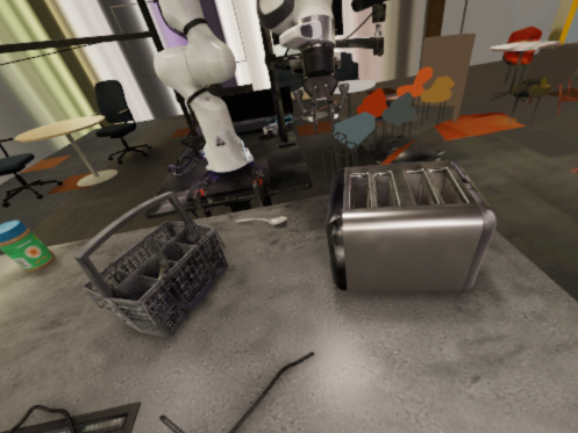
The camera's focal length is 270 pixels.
Of the peanut butter jar at <33, 257> and the dark gray basket at <135, 307>, which has the smaller depth?

The dark gray basket.

Compute the norm of the vector from the peanut butter jar at <33, 257> to the dark gray basket at <135, 307>.

0.532 m.

camera to the spot at <263, 409> distance pls

0.391 m.

The spot at <40, 432> is how far from the spot at <416, 384>?

0.597 m.

Taking depth into account, what's the distance between the spot at <173, 361> and the spot at <106, 382>?

0.116 m.

Range to the spot at <416, 384>?

0.367 m.

If I'm looking through this camera, how far away is the spot at <514, 345>?

0.380 m.

Give me the depth of the spot at <40, 432>.

0.439 m.

